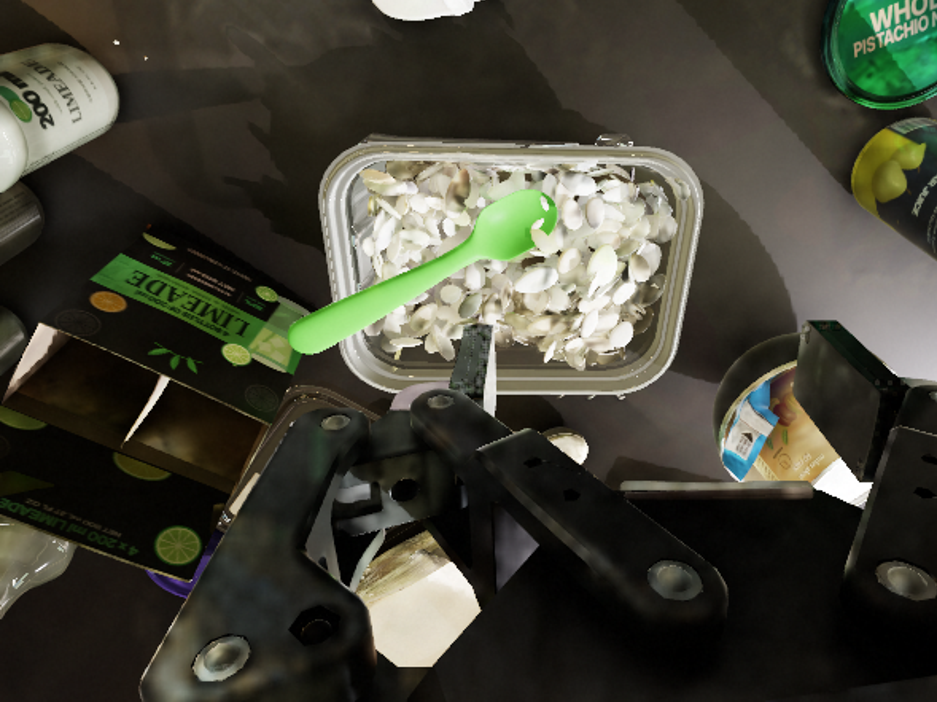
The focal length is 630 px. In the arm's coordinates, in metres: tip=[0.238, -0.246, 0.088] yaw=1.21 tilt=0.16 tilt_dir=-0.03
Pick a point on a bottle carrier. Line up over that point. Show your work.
Bottle carrier: pixel (209, 363)
Going straight down, the gripper lands at: (571, 163)
Gap right in the picture ≈ -0.183 m
Gap up in the picture ≈ -0.085 m
Picture right, in the arm's axes = (cos(yaw), sin(yaw)) = (cos(1.21), sin(1.21)) = (0.353, 0.936)
Picture up, in the arm's axes = (-sin(yaw), cos(yaw)) = (-0.936, 0.353)
Move = gap right · picture right + gap up · picture up = -0.183 · (0.353, 0.936) + (-0.085) · (-0.936, 0.353) = (0.015, -0.201) m
Goal = tip + move = (0.238, -0.246) + (0.015, -0.201) = (0.253, -0.447) m
Length of the move = √(0.015² + (-0.201)²) = 0.202 m
Lined up before moving (within 0.02 m)? 0.202 ≥ 0.02, so no
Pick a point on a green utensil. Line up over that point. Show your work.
Green utensil: pixel (505, 225)
Going straight down, the gripper lands at: (571, 163)
Gap right in the picture ≈ -0.032 m
Gap up in the picture ≈ -0.039 m
Picture right, in the arm's axes = (cos(yaw), sin(yaw)) = (cos(1.21), sin(1.21)) = (0.353, 0.936)
Picture up, in the arm's axes = (-sin(yaw), cos(yaw)) = (-0.936, 0.353)
Move = gap right · picture right + gap up · picture up = -0.032 · (0.353, 0.936) + (-0.039) · (-0.936, 0.353) = (0.025, -0.044) m
Goal = tip + move = (0.238, -0.246) + (0.025, -0.044) = (0.263, -0.290) m
Length of the move = √(0.025² + (-0.044)²) = 0.051 m
Lined up before moving (within 0.02 m)? 0.051 ≥ 0.02, so no
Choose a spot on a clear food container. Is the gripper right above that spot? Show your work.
Clear food container: pixel (349, 274)
Going straight down, the gripper lands at: (571, 163)
Gap right in the picture ≈ -0.114 m
Gap up in the picture ≈ -0.055 m
Picture right, in the arm's axes = (cos(yaw), sin(yaw)) = (cos(1.21), sin(1.21)) = (0.353, 0.936)
Picture up, in the arm's axes = (-sin(yaw), cos(yaw)) = (-0.936, 0.353)
Move = gap right · picture right + gap up · picture up = -0.114 · (0.353, 0.936) + (-0.055) · (-0.936, 0.353) = (0.011, -0.126) m
Goal = tip + move = (0.238, -0.246) + (0.011, -0.126) = (0.249, -0.372) m
Length of the move = √(0.011² + (-0.126)²) = 0.126 m
Lined up (within 0.02 m)? 0.126 ≥ 0.02, so no
